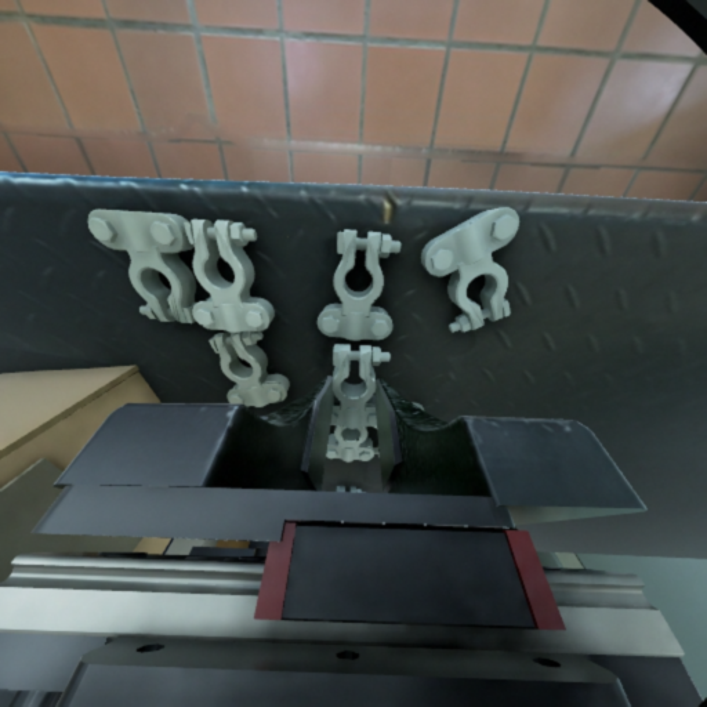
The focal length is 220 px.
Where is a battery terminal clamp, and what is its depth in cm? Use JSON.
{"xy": [120, 231], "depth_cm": 11.5}
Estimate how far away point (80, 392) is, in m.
0.147
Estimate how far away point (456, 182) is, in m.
0.894
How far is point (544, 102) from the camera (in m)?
0.775
